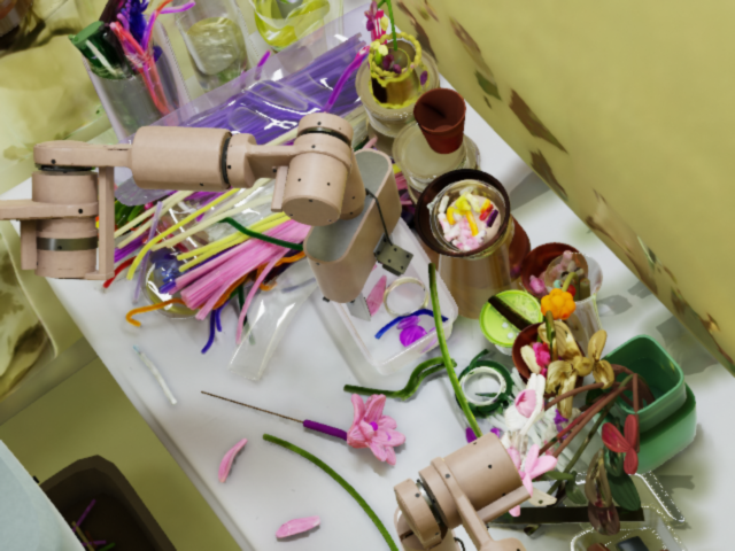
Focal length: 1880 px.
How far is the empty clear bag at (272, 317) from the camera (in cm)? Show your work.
Physical size ≈ 4.9 cm
Opposite edges: (253, 305), (287, 326)
Size in the image = sqrt((287 - 253)^2 + (326 - 305)^2) = 40 px
Depth = focal length * physical size / size in the image = 1880 * 4.9 / 40 = 230.3 cm
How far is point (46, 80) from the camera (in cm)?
251.1
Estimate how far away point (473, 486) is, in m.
1.645
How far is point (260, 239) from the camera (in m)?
2.193
